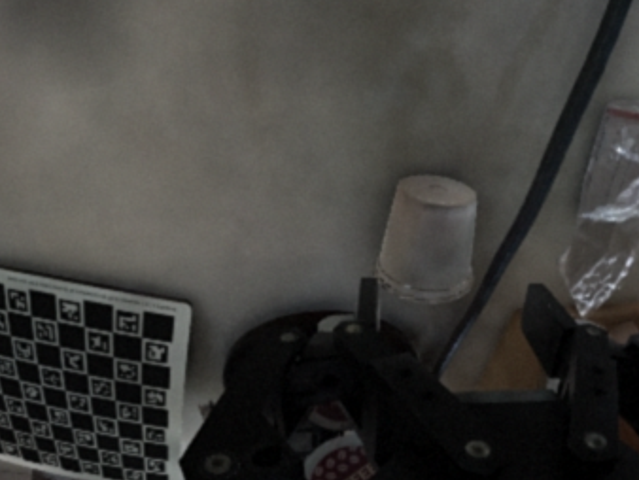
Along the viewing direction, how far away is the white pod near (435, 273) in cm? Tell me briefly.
About 17.6 cm from the camera.

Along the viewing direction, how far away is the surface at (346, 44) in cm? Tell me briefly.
About 15.7 cm from the camera.

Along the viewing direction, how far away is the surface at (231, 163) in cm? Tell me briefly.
About 19.0 cm from the camera.

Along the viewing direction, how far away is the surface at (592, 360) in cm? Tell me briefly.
About 8.8 cm from the camera.

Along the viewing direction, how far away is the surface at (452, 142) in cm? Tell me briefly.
About 18.5 cm from the camera.

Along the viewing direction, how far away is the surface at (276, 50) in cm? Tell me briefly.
About 15.7 cm from the camera.

